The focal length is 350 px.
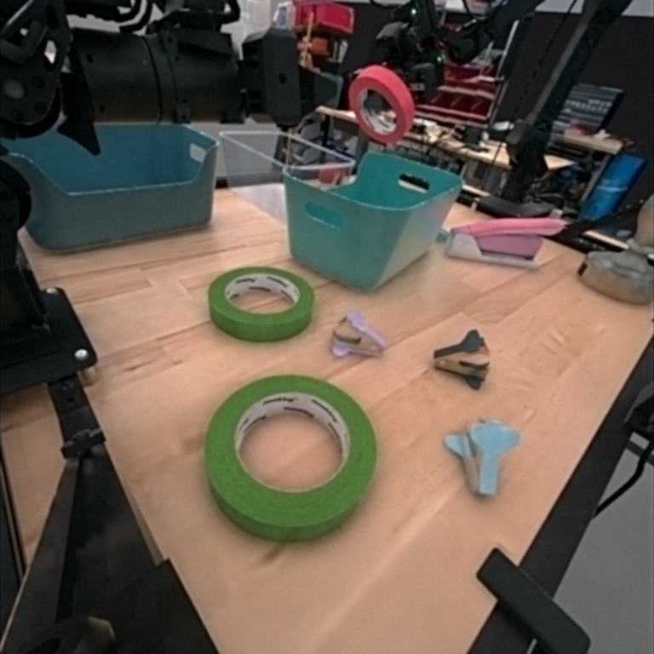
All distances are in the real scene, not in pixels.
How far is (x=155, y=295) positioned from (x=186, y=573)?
0.295 meters

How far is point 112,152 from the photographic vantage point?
55.8 centimetres

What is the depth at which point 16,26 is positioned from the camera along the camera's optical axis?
0.185 meters

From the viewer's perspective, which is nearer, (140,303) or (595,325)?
(140,303)

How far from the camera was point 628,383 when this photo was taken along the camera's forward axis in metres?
0.403

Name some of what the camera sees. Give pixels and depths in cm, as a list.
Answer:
- green tape [276,278]: 43.0 cm
- pink stapler [487,236]: 58.1 cm
- teal bin [369,213]: 39.1 cm
- light blue staple remover [488,434]: 25.7 cm

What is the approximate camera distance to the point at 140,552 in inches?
2.09

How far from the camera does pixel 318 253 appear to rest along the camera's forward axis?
0.472 meters

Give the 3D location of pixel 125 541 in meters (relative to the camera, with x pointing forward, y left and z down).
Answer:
(0.059, 0.034, 0.036)

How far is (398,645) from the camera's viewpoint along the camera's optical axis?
0.625 feet

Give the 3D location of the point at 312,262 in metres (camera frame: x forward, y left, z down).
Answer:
(0.489, 0.020, -0.090)

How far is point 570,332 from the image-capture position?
468 millimetres

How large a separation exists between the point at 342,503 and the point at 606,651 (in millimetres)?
1213

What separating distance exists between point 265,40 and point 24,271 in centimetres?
23.5

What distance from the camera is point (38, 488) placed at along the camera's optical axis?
227 millimetres

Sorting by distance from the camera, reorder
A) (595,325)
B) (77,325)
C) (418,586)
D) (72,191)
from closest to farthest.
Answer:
(418,586)
(77,325)
(595,325)
(72,191)

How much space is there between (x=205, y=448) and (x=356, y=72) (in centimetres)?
73.5

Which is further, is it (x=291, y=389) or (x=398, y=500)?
(x=291, y=389)
